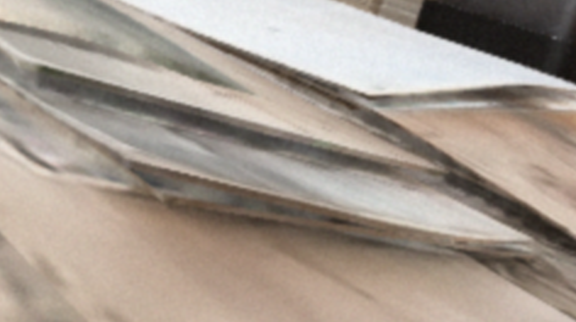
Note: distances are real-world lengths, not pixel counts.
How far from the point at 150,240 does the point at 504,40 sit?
636mm

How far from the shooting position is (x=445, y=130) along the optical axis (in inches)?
9.68

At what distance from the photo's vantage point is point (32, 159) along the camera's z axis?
0.115m

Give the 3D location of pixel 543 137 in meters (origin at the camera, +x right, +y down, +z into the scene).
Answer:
(0.081, -0.007, 0.271)

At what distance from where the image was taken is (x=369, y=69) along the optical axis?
0.924 ft

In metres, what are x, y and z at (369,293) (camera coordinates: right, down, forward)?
(0.012, 0.019, 0.119)

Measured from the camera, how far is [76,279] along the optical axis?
0.080 metres

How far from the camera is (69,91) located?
15.1 cm

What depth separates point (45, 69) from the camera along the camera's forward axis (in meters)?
0.135

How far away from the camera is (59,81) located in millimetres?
157

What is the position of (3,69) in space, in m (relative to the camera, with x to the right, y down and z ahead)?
(-0.052, -0.017, 0.148)

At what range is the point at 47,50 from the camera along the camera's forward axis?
150 millimetres

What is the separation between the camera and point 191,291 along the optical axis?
9.0 cm

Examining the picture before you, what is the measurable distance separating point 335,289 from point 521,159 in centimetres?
14.0

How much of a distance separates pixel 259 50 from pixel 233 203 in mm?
168
